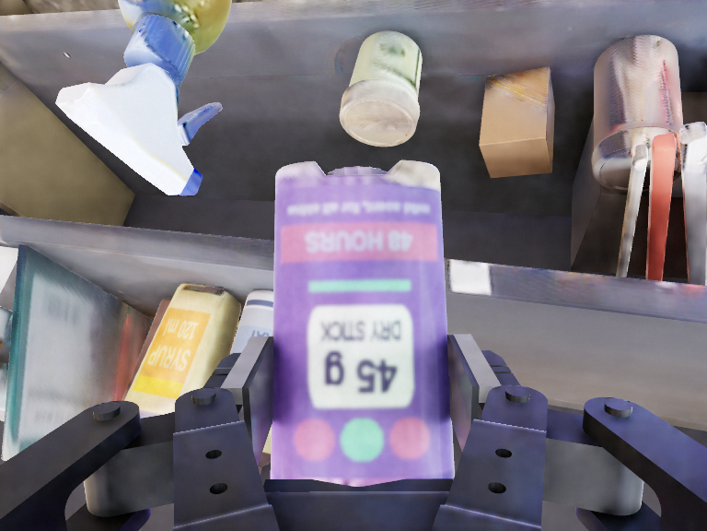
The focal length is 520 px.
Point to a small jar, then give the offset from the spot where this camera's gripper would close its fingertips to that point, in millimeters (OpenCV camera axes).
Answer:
[380, 53], offset (15, -168, 186)

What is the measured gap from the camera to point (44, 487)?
83 mm

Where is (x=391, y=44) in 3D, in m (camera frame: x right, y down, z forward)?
(0.025, -0.145, 0.341)

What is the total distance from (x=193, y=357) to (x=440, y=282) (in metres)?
0.207

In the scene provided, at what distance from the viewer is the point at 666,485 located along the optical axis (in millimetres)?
83

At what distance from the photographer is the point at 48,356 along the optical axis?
319 mm

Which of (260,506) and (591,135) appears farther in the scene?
(591,135)

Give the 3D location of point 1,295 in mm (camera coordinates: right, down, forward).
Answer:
(-227, 19, 335)

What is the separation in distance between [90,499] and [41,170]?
504mm

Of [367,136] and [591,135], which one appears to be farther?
[591,135]

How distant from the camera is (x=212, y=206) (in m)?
0.622

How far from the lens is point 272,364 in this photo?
148 millimetres

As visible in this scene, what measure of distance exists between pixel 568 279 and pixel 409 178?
0.449 feet

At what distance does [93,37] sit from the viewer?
1.341 feet

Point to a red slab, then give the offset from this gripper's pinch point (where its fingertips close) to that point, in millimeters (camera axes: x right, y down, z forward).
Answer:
(655, 228), offset (194, -55, 186)

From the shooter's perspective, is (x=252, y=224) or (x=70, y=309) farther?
(x=252, y=224)

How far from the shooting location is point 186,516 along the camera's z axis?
68 mm

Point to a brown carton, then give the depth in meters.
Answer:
(506,110), 0.352 meters

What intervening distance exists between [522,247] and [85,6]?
46.6 cm

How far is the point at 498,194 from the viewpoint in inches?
20.00
